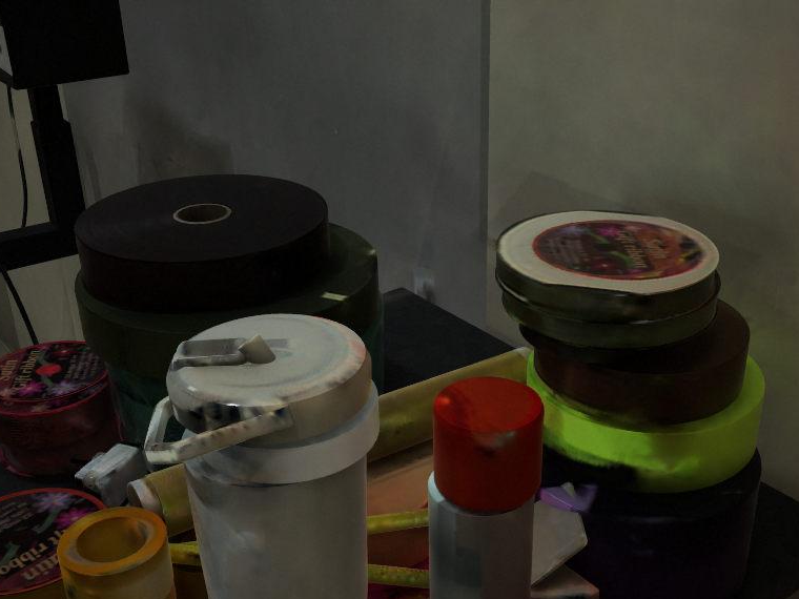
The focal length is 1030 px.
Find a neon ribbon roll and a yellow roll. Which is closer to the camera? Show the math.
Neon ribbon roll: pixel (674, 454), depth ≈ 61.6 cm
Yellow roll: pixel (105, 589), depth ≈ 50.2 cm
Depths: 50.2 < 61.6
Closer: yellow roll
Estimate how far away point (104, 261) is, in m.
0.707
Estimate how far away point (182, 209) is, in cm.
77.8
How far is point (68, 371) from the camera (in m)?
0.802
